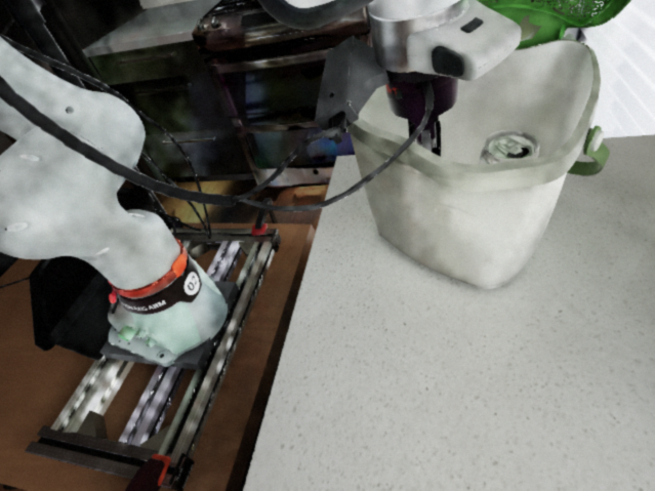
How far does the camera sit from point (23,262)? (in centimetres) 99
How far does the camera sit from point (7,268)? (in centimetres) 98
How far does the camera sit from point (57,487)? (in centimetres) 58
How far does the camera sit from point (359,254)? (in centimetres) 55
How far does the camera sit from point (439,169)? (in centimetres) 34
How far does the camera sit from point (489,298)? (in centimetres) 46
For this image, determine the depth of point (551,309). (in centimetres) 44
Report the point-to-point distance between point (7,268) and point (57,487). (in centimetres) 66
